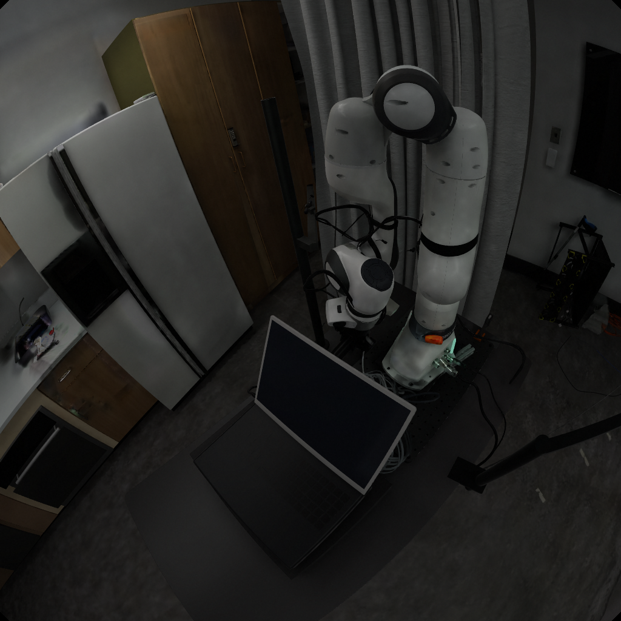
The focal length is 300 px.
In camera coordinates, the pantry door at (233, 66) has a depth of 1277 millimeters.
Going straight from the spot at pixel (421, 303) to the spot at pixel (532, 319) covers 1754 millimeters.
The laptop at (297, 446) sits 604 millimeters from the camera.
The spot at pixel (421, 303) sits 660 millimeters from the camera.
